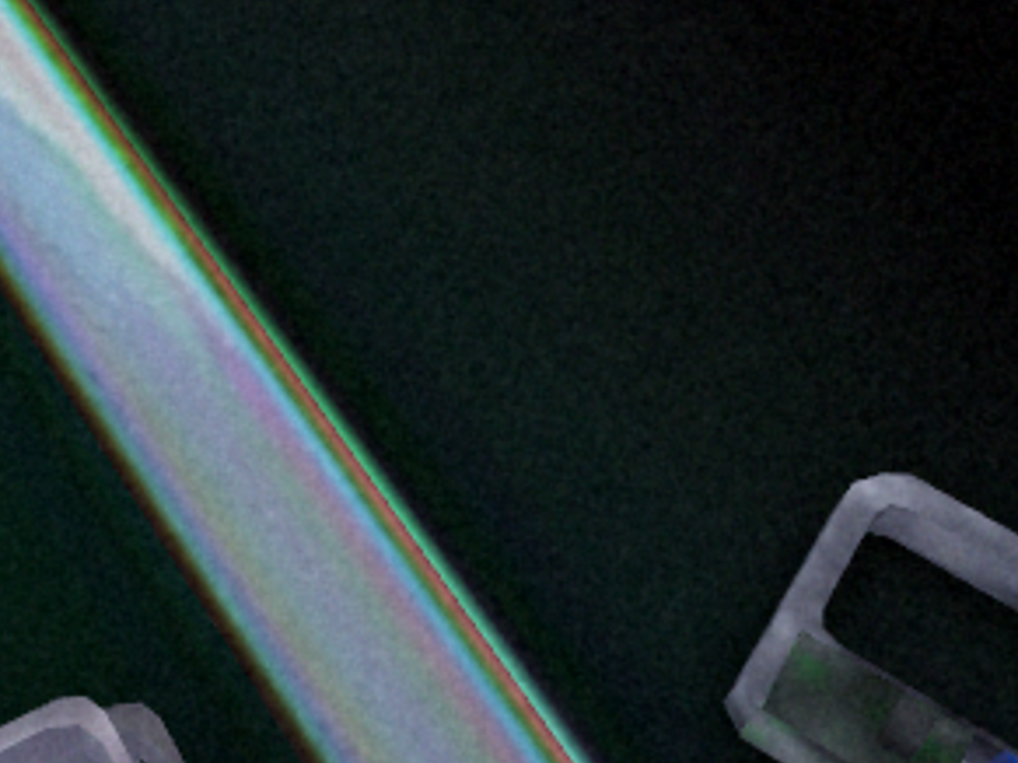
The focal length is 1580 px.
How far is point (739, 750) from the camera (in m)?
0.274
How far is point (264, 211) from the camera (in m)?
0.324
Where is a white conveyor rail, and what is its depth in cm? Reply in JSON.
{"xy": [400, 712], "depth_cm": 26.8}
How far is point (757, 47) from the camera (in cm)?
36.1
